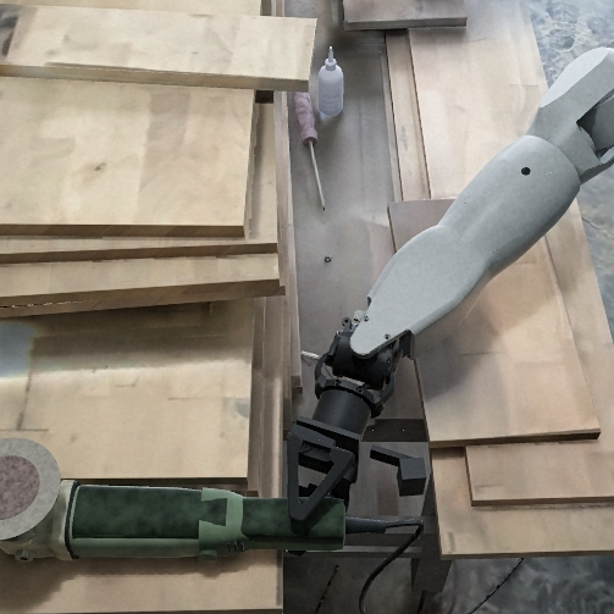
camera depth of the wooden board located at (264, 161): 980 mm
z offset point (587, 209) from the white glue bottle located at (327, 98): 1001 mm
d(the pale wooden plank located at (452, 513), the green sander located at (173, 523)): 331 mm
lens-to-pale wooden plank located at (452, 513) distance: 1032 mm
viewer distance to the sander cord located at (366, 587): 1033 mm
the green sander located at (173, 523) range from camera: 871 mm
